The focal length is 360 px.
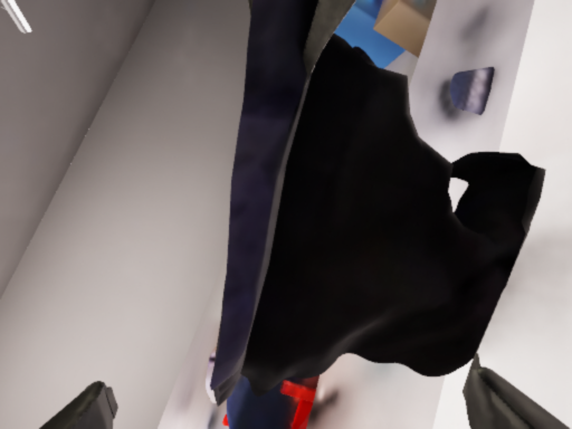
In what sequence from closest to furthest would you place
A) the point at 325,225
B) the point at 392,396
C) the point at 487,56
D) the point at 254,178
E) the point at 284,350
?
the point at 254,178 → the point at 325,225 → the point at 284,350 → the point at 392,396 → the point at 487,56

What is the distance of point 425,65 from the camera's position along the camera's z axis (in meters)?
1.022

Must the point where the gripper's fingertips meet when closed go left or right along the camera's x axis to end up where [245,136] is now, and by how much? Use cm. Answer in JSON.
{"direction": "left", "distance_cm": 2.0}

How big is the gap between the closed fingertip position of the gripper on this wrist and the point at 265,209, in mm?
92

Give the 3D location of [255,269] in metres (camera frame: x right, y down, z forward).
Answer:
(-0.015, 0.028, 0.179)

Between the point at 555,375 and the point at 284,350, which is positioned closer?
the point at 284,350

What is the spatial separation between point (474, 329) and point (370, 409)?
1.721 feet

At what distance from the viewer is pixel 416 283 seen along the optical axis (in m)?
0.336

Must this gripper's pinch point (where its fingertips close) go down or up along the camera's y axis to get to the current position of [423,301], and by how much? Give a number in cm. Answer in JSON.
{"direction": "down", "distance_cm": 3.8}

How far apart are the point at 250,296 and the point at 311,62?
0.123 m

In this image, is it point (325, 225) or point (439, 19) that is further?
point (439, 19)

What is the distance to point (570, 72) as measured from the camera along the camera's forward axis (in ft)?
1.665

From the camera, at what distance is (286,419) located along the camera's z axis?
149.8cm

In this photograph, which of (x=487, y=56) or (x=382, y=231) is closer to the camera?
(x=382, y=231)

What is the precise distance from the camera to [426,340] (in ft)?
1.270

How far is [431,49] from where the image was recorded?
1.032m

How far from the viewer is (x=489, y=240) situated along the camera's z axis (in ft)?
1.152

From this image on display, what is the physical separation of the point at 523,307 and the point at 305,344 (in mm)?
291

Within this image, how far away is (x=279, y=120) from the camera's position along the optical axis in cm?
16.8

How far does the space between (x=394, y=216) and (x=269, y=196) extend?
0.180m

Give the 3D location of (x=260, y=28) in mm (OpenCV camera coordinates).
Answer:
(-11, -84, 162)

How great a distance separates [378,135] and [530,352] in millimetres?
321

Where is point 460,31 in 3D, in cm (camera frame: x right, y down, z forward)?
(50.8, -53.1, 103.8)

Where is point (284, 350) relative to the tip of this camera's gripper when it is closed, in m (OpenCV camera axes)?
(-0.003, 0.077, 0.231)

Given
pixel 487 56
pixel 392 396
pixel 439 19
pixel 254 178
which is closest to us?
pixel 254 178

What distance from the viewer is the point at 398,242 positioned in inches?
12.74

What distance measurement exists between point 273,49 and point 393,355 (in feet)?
1.186
